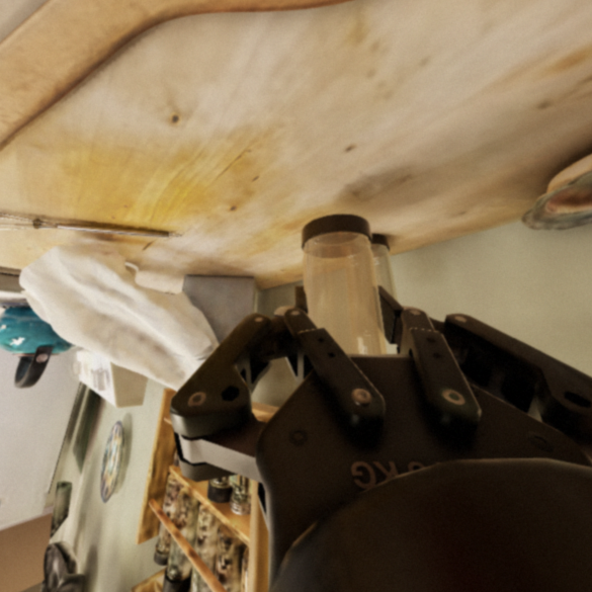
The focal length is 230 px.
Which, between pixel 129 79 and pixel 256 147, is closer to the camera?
pixel 129 79

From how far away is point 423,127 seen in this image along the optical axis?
11.6 cm

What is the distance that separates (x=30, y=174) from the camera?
0.137 meters

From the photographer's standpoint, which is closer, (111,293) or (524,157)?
(524,157)

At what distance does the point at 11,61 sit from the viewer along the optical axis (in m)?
0.069

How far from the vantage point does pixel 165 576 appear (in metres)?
0.402

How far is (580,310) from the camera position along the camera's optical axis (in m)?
0.206

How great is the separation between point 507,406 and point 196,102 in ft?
0.564

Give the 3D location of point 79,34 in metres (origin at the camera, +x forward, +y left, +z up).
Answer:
(0.063, 0.080, 0.097)

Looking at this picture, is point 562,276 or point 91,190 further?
point 562,276

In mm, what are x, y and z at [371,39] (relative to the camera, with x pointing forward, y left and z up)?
(76, -30, 104)

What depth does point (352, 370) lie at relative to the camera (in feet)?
0.260

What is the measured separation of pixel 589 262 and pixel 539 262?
0.028 meters

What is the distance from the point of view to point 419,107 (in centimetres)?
10.5

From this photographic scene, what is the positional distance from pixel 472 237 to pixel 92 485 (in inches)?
62.39

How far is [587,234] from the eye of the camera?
0.667 feet

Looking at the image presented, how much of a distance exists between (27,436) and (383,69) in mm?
1613
